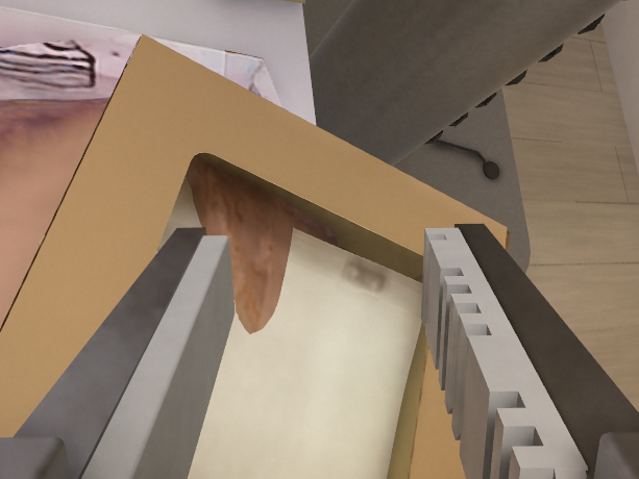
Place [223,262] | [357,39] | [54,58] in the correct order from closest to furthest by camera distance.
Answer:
[223,262]
[54,58]
[357,39]

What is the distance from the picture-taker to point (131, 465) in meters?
0.041

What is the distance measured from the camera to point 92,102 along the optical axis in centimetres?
27.2

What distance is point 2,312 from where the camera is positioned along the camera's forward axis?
24.0 centimetres

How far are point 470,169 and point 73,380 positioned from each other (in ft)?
3.044

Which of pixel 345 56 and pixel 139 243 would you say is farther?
pixel 345 56

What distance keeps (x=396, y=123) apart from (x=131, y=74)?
455 mm

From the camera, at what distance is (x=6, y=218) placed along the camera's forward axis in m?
0.250

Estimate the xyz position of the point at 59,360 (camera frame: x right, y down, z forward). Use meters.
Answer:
(-0.067, 0.031, 0.170)

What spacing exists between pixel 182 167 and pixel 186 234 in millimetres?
132

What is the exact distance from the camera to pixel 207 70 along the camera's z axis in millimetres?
222

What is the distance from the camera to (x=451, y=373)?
0.062 m

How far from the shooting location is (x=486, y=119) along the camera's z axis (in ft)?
3.213

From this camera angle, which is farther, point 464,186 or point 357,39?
point 464,186

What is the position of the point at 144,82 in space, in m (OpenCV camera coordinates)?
(-0.055, -0.050, 0.209)

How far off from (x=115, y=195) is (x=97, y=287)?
29 millimetres

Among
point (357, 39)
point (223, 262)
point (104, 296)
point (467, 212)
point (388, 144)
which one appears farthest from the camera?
point (388, 144)

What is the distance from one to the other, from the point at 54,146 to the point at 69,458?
0.241m

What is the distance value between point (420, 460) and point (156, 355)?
17.6 cm

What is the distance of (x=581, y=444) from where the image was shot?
1.63 inches

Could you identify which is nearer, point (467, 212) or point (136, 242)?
point (136, 242)

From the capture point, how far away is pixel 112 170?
0.636 feet

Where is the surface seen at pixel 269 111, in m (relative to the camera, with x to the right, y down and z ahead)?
(-0.017, -0.044, 0.229)
